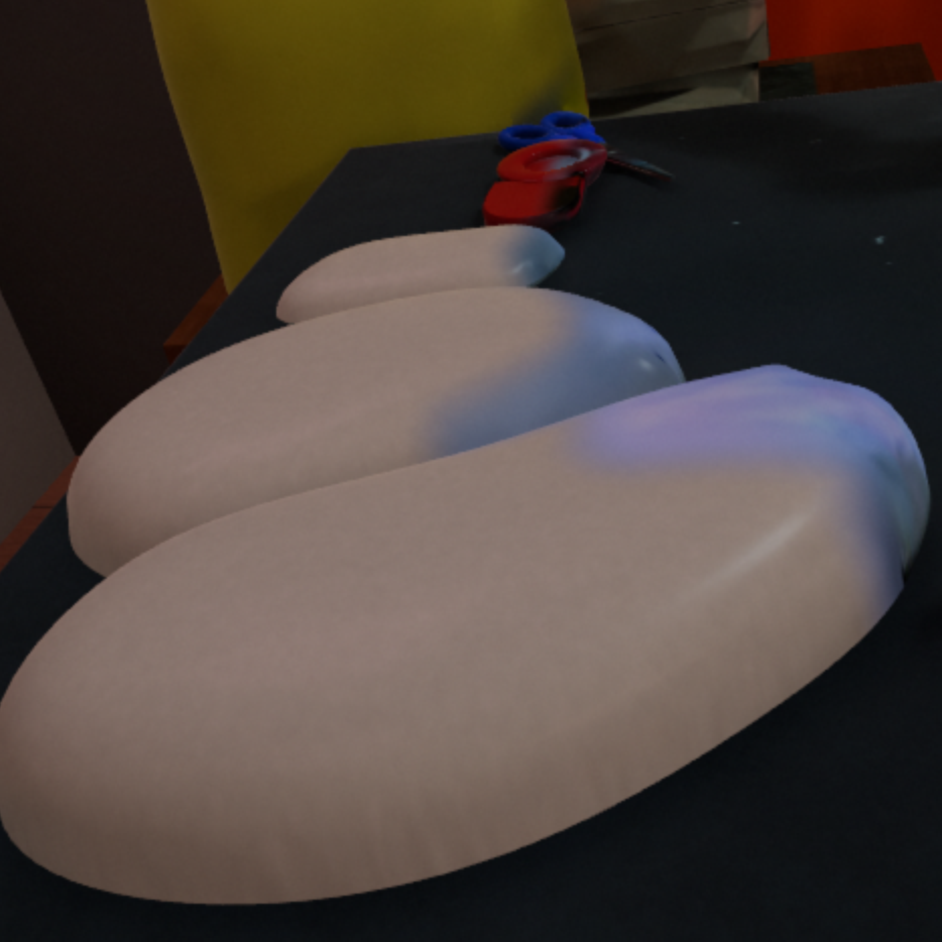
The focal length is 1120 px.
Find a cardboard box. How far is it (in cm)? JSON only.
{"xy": [704, 51], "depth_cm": 97.3}
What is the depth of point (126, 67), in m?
1.70
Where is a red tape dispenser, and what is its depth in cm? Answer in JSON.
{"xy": [555, 192], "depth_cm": 62.5}
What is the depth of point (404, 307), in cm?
46.4
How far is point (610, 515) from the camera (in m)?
0.32
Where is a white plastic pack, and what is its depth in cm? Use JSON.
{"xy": [347, 731], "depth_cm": 27.5}
